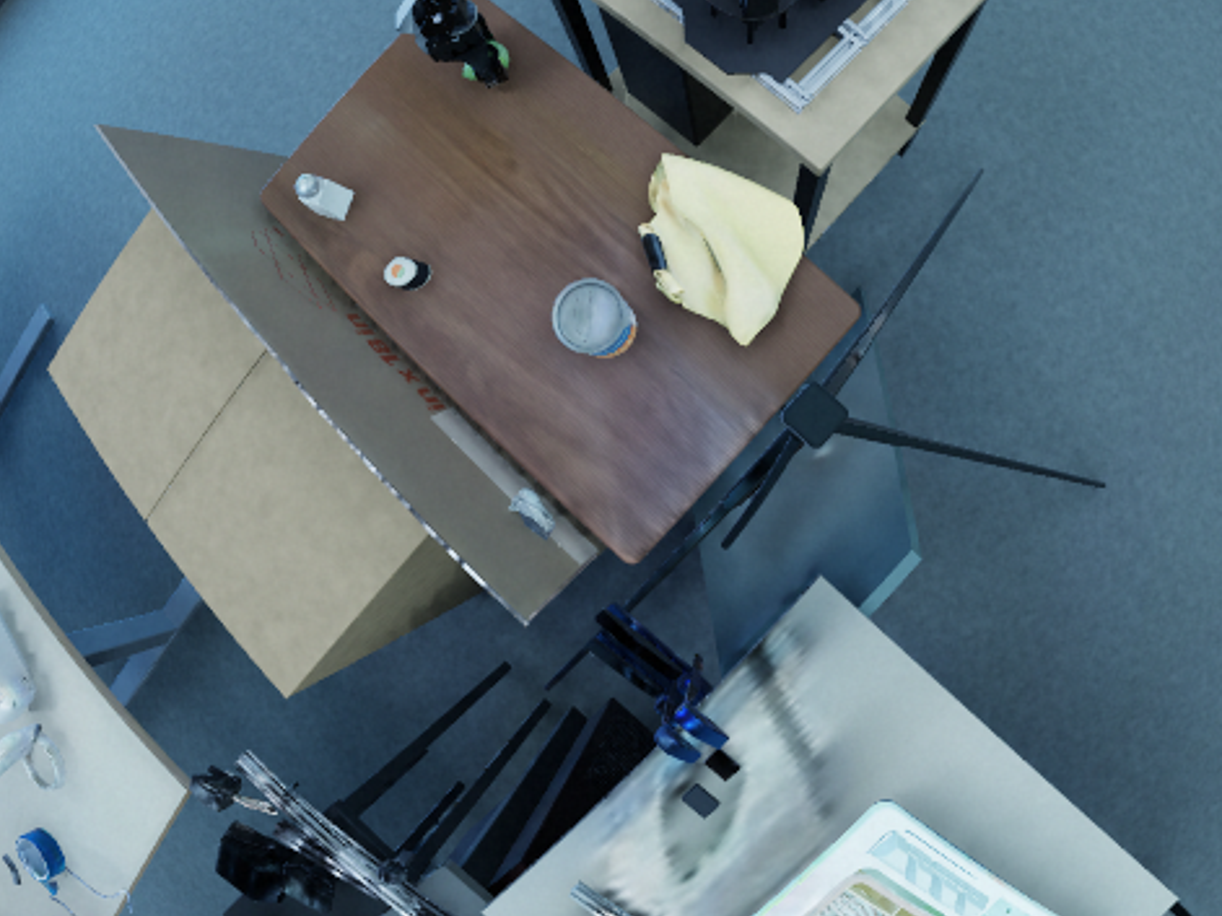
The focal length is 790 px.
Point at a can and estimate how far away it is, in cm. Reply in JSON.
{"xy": [595, 310], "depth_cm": 69.7}
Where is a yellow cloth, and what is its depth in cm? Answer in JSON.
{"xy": [719, 229], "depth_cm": 74.1}
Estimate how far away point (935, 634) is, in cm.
136.4
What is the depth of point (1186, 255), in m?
1.357
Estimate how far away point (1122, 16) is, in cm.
140.5
